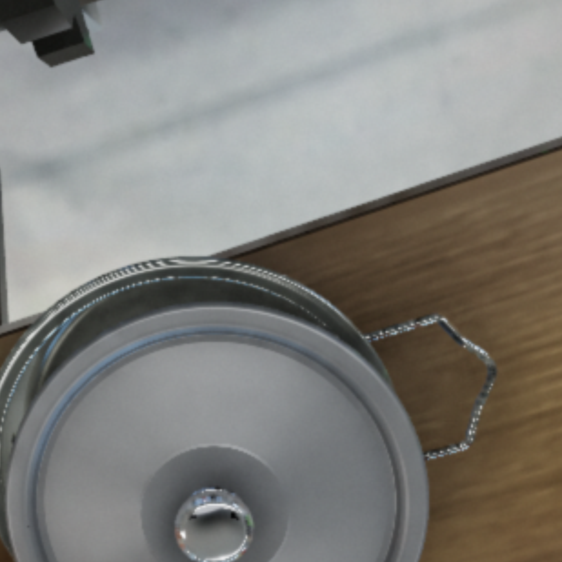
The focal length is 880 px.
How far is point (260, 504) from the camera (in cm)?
20.3
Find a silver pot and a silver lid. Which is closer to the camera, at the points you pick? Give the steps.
Silver pot: pixel (57, 341), depth: about 22.7 cm
Silver lid: pixel (190, 446), depth: about 20.0 cm
Comparison: 20.0 < 22.7
Answer: silver lid
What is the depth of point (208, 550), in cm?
19.5
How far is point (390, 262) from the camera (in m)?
0.220
